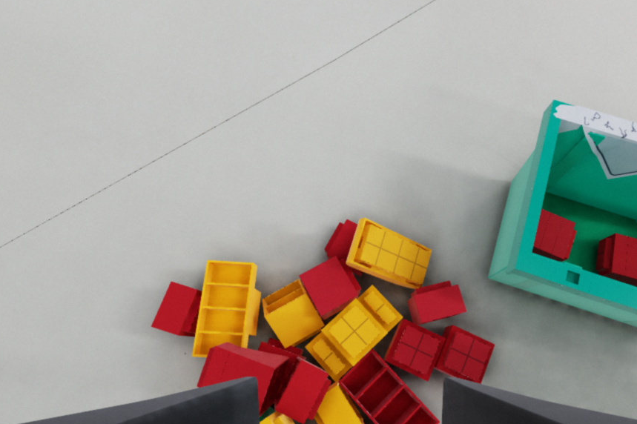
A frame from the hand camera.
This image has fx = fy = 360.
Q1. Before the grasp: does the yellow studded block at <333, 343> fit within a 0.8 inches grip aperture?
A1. no

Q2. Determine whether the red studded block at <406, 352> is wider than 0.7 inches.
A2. yes

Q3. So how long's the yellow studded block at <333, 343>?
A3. approximately 2.5 inches

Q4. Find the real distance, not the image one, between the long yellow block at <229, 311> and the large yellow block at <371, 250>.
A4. approximately 4.1 inches

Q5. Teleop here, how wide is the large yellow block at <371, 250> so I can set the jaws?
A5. approximately 1.4 inches

